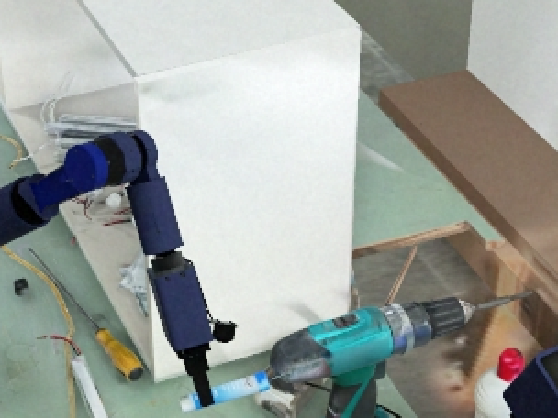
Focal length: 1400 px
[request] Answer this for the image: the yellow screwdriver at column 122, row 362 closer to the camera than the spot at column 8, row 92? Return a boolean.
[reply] true
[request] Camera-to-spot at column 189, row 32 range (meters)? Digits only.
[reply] 1.74
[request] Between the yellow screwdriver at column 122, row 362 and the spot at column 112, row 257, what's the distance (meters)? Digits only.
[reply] 0.26
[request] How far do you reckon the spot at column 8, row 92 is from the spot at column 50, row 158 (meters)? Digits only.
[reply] 0.19
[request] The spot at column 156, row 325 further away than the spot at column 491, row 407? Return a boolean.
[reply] true
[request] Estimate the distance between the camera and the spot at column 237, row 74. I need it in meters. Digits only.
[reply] 1.69
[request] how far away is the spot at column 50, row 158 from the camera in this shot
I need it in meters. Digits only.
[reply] 2.34
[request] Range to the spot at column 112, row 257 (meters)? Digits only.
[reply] 2.11
